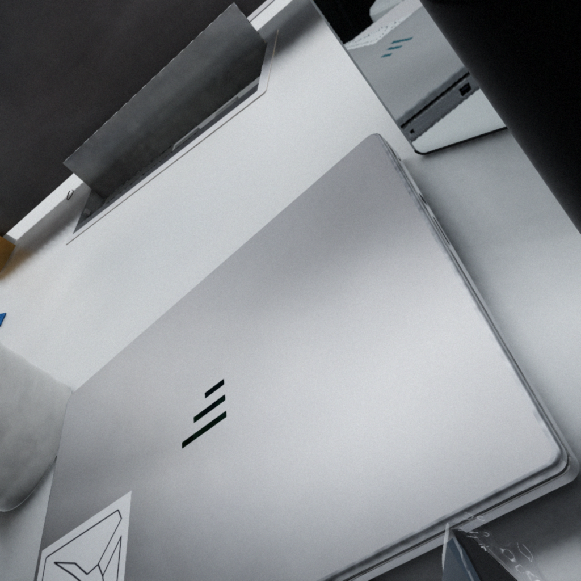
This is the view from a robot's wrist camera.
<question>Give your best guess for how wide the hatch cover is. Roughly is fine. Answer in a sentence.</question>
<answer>In reality, the hatch cover is 7cm wide.</answer>
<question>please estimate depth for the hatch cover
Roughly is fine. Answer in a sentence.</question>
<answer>From where the picture was taken, the hatch cover is about 69cm away.</answer>
